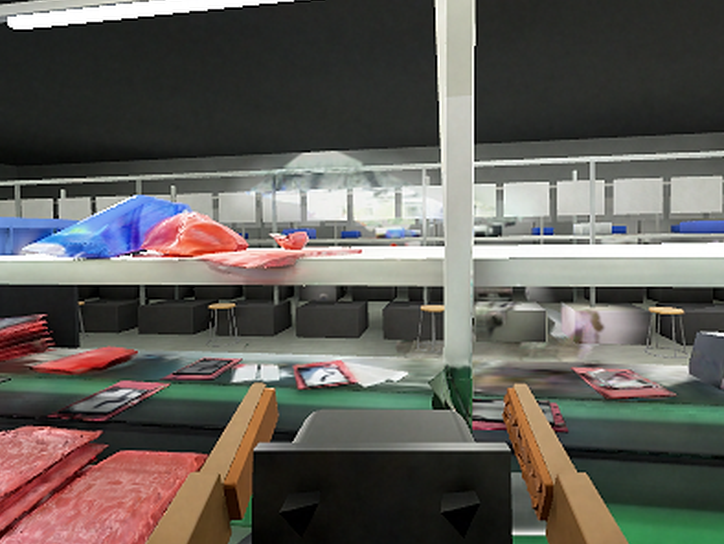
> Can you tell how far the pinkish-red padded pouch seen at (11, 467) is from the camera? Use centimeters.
Approx. 75.2 cm
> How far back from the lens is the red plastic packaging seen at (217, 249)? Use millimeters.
Approx. 799 mm
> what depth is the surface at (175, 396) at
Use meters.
Approx. 1.402 m
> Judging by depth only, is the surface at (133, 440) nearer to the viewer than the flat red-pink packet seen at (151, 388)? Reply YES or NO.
YES
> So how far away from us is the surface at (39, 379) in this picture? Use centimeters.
Approx. 163.0 cm
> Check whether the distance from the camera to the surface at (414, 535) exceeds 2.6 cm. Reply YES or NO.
YES
